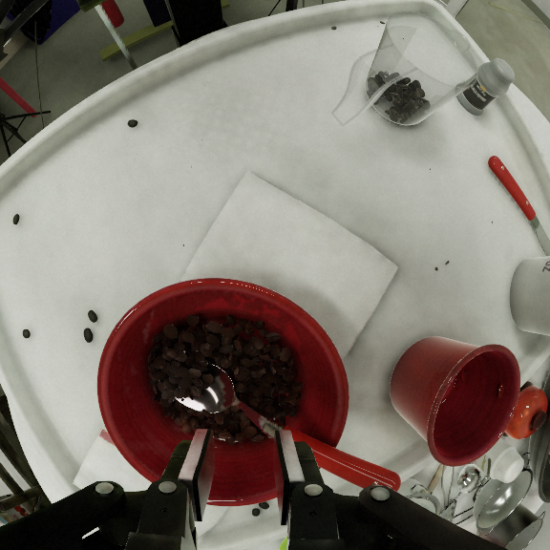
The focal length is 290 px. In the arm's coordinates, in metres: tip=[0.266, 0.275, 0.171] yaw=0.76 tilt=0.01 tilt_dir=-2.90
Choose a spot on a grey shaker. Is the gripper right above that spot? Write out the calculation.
Grey shaker: pixel (497, 75)
Where the gripper would land: (249, 375)
Gap right in the picture: about 0.234 m
Gap up in the picture: about 0.267 m
Picture right, in the arm's axes = (cos(yaw), sin(yaw)) = (cos(0.76), sin(0.76)) = (0.725, 0.689)
Picture up, in the arm's axes = (-sin(yaw), cos(yaw)) = (-0.689, 0.725)
Move = gap right * picture right + gap up * picture up = 0.234 * (0.725, 0.689) + 0.267 * (-0.689, 0.725) = (-0.014, 0.355) m
Goal = tip + move = (0.266, 0.275) + (-0.014, 0.355) = (0.252, 0.630) m
Length of the move = sqrt((-0.014)^2 + 0.355^2) = 0.355 m
Lined up (within 0.02 m)? 0.355 >= 0.02, so no
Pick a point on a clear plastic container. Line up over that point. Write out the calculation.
Clear plastic container: pixel (440, 70)
Where the gripper would land: (249, 375)
Gap right in the picture: about 0.169 m
Gap up in the picture: about 0.260 m
Picture right, in the arm's axes = (cos(yaw), sin(yaw)) = (cos(0.76), sin(0.76)) = (0.725, 0.689)
Picture up, in the arm's axes = (-sin(yaw), cos(yaw)) = (-0.689, 0.725)
Move = gap right * picture right + gap up * picture up = 0.169 * (0.725, 0.689) + 0.260 * (-0.689, 0.725) = (-0.057, 0.305) m
Goal = tip + move = (0.266, 0.275) + (-0.057, 0.305) = (0.209, 0.580) m
Length of the move = sqrt((-0.057)^2 + 0.305^2) = 0.310 m
Lined up before moving (within 0.02 m)? 0.310 >= 0.02, so no
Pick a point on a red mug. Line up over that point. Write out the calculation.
Red mug: pixel (427, 393)
Where the gripper would land: (249, 375)
Gap right in the picture: about 0.119 m
Gap up in the picture: about -0.003 m
Picture right, in the arm's axes = (cos(yaw), sin(yaw)) = (cos(0.76), sin(0.76)) = (0.725, 0.689)
Picture up, in the arm's axes = (-sin(yaw), cos(yaw)) = (-0.689, 0.725)
Move = gap right * picture right + gap up * picture up = 0.119 * (0.725, 0.689) + (-0.003) * (-0.689, 0.725) = (0.088, 0.080) m
Goal = tip + move = (0.266, 0.275) + (0.088, 0.080) = (0.354, 0.355) m
Length of the move = sqrt(0.088^2 + 0.080^2) = 0.119 m
Lined up before moving (within 0.02 m)? 0.119 >= 0.02, so no
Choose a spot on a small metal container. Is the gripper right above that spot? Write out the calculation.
Small metal container: pixel (495, 497)
Where the gripper would land: (249, 375)
Gap right in the picture: about 0.328 m
Gap up in the picture: about -0.221 m
Picture right, in the arm's axes = (cos(yaw), sin(yaw)) = (cos(0.76), sin(0.76)) = (0.725, 0.689)
Picture up, in the arm's axes = (-sin(yaw), cos(yaw)) = (-0.689, 0.725)
Move = gap right * picture right + gap up * picture up = 0.328 * (0.725, 0.689) + (-0.221) * (-0.689, 0.725) = (0.390, 0.066) m
Goal = tip + move = (0.266, 0.275) + (0.390, 0.066) = (0.656, 0.341) m
Length of the move = sqrt(0.390^2 + 0.066^2) = 0.396 m
Lined up (within 0.02 m)? 0.396 >= 0.02, so no
